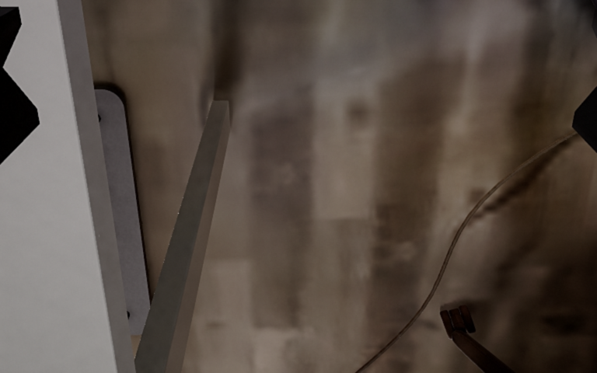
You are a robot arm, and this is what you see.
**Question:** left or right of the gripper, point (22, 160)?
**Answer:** left

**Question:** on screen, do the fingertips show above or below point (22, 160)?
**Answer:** above

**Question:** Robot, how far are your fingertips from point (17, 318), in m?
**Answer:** 0.187 meters

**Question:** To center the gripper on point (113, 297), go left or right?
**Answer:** left

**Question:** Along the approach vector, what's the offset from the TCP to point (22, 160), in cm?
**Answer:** 8.1 centimeters

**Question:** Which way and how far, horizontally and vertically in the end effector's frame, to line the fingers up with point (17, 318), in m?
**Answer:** left: 0.110 meters; down: 0.129 meters

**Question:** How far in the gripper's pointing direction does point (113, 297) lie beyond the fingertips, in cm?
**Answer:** 9.0 centimeters

